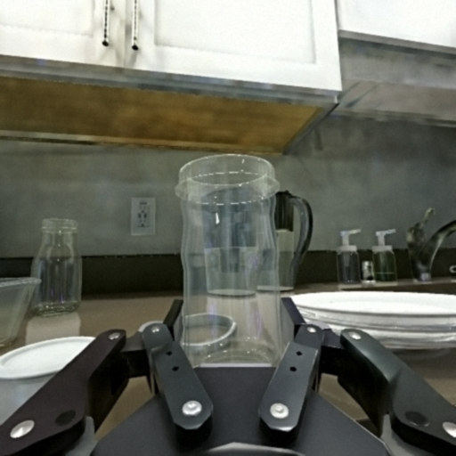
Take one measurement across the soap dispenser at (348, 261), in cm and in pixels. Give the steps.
Actual size ~ 16.6 cm
Edge pixels: (348, 230), (348, 284)
Size in pixels = 284 - 230 = 54 px
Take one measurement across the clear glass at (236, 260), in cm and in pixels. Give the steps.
Actual size ~ 5.9 cm
Edge pixels: (181, 262), (278, 259)
Size in pixels = sqrt((278 - 181)**2 + (262 - 259)**2) = 97 px
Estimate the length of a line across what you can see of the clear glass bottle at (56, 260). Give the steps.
Actual size ~ 16.5 cm
Edge pixels: (54, 316), (59, 219)
Size in pixels = sqrt((59 - 54)**2 + (316 - 219)**2) = 97 px
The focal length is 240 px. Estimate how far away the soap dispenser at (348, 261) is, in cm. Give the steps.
Depth = focal length * actual size / size in pixels = 240 * 16.6 / 54 = 73.8 cm
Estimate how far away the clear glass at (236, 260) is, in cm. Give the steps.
Depth = focal length * actual size / size in pixels = 240 * 5.9 / 97 = 14.6 cm
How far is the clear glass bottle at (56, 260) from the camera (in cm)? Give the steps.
Depth = focal length * actual size / size in pixels = 240 * 16.5 / 97 = 40.8 cm
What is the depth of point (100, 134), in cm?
71.0
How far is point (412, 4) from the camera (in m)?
0.616
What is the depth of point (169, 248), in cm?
74.5
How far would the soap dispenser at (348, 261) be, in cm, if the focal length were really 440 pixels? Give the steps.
Depth = focal length * actual size / size in pixels = 440 * 16.6 / 54 = 135.3 cm
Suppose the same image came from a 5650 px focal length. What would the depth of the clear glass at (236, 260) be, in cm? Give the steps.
Depth = focal length * actual size / size in pixels = 5650 * 5.9 / 97 = 343.7 cm
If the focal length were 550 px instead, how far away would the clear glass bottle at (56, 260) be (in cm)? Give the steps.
Depth = focal length * actual size / size in pixels = 550 * 16.5 / 97 = 93.6 cm
